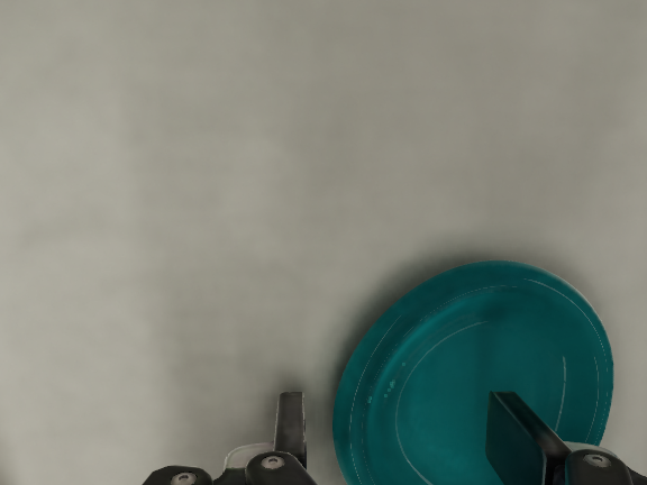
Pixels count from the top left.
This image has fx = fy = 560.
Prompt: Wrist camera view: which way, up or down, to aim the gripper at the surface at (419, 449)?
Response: down

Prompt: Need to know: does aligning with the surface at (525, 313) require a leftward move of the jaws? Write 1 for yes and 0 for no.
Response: 0

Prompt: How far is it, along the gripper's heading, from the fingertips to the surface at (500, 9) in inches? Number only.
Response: 0.7

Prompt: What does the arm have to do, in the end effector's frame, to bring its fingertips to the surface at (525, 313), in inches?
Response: 1.7 right, then 1.1 up, then 0.6 forward

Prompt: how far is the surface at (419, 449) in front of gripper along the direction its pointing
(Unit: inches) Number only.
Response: 0.4

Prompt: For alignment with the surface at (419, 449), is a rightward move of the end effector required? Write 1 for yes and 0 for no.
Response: 1

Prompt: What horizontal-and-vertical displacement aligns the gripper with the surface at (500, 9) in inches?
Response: 1.1 right, then 4.5 up

